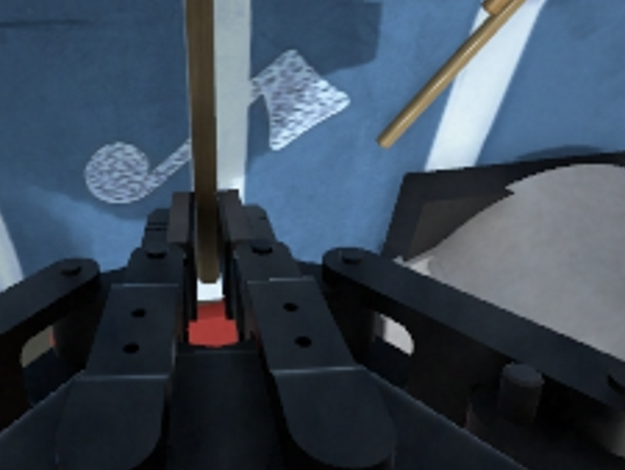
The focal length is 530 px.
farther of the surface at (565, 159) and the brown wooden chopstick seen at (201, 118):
the surface at (565, 159)
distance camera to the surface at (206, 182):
14.6cm
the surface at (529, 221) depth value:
30.8cm
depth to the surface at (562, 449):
8.6cm
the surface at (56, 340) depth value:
10.4cm
